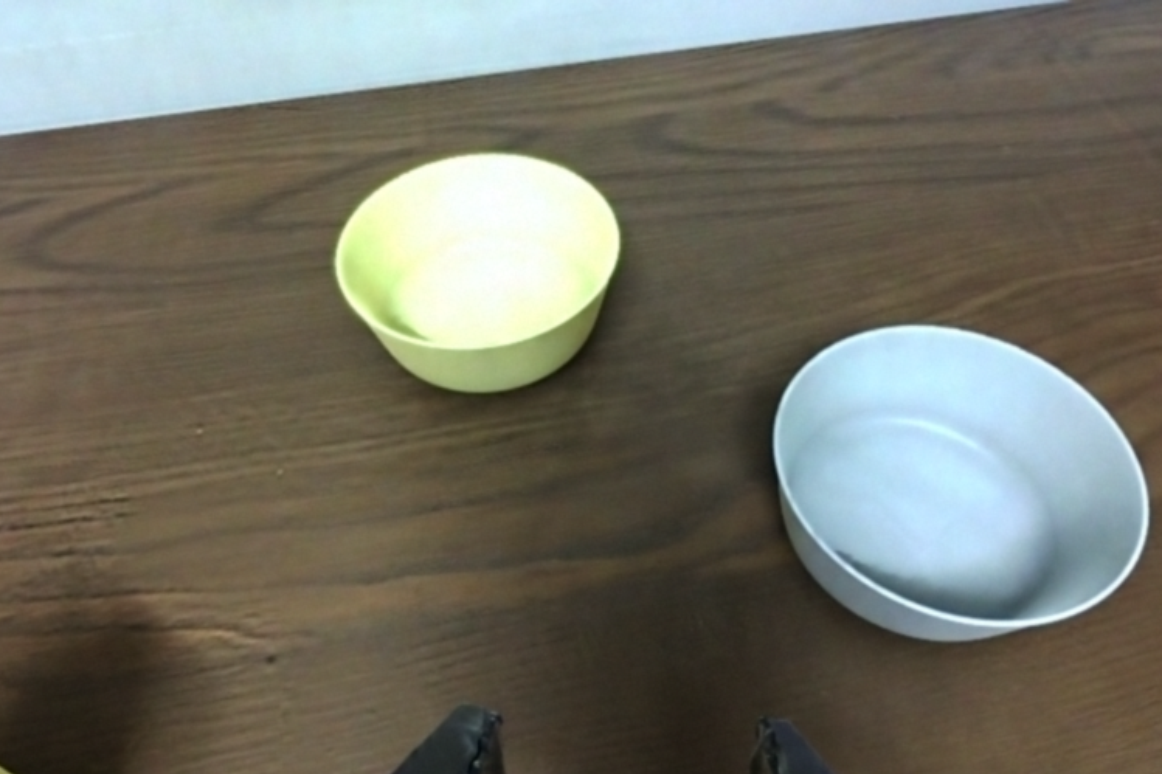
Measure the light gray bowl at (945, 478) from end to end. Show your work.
True size ≈ 12.2 cm
Edge pixels: (780, 503), (1135, 456)
Size in the image = √((1135 - 780)² + (503 - 456)²) = 358 px
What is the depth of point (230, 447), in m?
0.337
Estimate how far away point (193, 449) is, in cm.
33.8
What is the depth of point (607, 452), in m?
0.329
